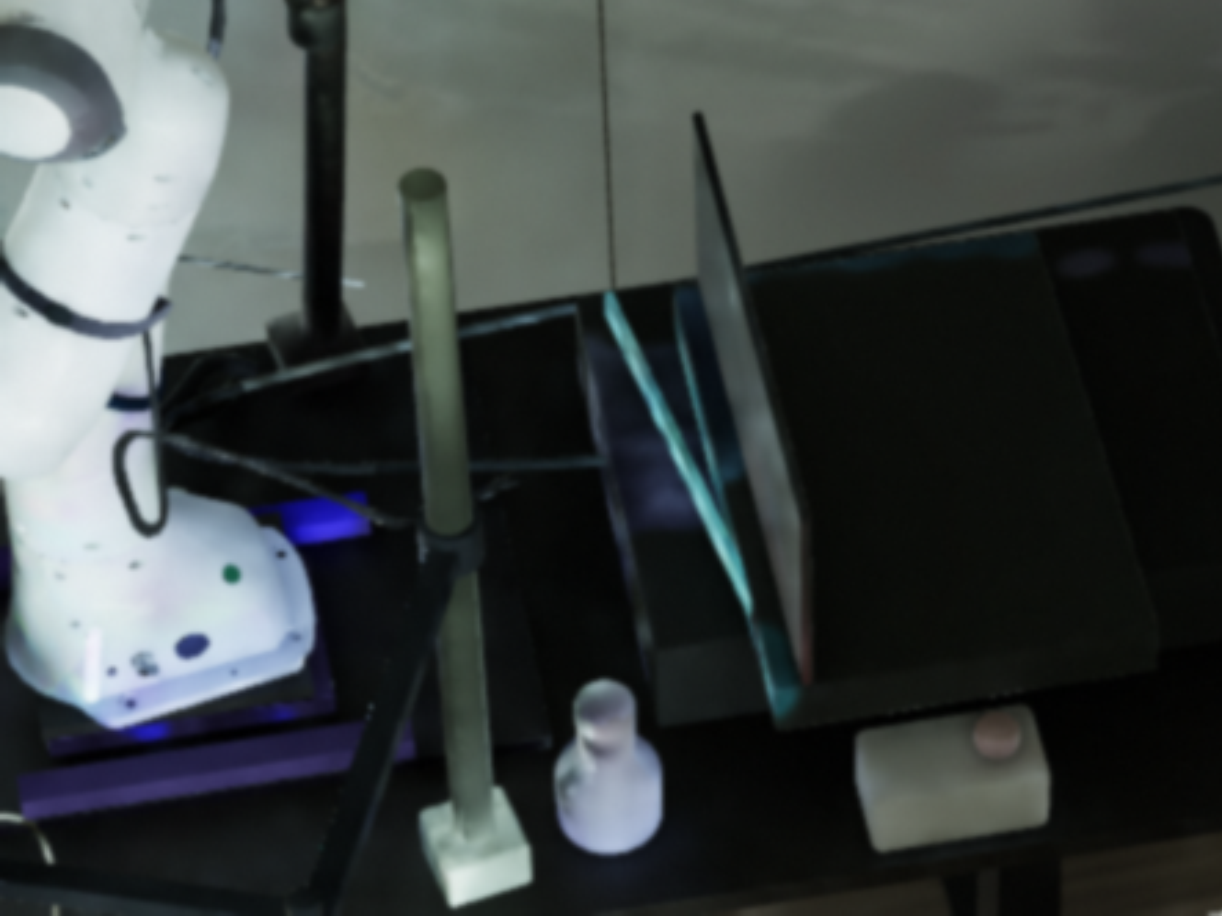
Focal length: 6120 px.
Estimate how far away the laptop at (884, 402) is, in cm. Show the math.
Real size ≈ 31.1 cm
Endpoints: (678, 467), (1069, 345)
Size in pixels = √((1069 - 678)² + (467 - 345)²) = 410 px
Distance = focal length · real size / size in pixels = 6120 · 31.1 / 410 = 464.2 cm
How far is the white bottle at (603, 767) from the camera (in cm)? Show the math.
Real size ≈ 7.6 cm
Endpoints: (555, 767), (661, 767)
Size in pixels = 661 - 555 = 106 px
Distance = focal length · real size / size in pixels = 6120 · 7.6 / 106 = 438.8 cm
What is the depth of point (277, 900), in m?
3.88
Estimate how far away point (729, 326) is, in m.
4.45
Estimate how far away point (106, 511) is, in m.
4.32
